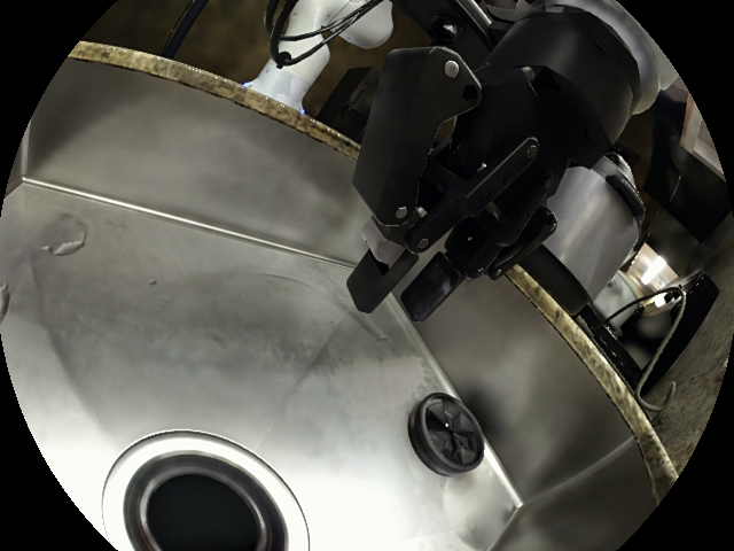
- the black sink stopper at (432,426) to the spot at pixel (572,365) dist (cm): 14.4
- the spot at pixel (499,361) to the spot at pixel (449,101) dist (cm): 24.9
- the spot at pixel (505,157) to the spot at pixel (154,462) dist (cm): 21.6
